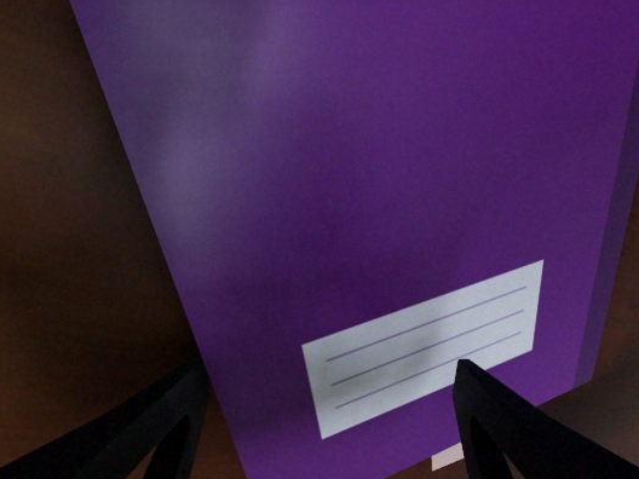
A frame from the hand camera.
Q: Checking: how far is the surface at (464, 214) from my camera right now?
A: Looks like 11.2 cm.
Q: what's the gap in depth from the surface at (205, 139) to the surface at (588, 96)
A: Roughly 2.7 cm.
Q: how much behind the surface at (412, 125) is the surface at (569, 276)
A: Depth difference is 4.3 cm.
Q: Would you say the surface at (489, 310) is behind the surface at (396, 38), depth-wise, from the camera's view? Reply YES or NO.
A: YES
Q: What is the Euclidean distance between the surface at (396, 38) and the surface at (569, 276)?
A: Close to 10.6 cm.
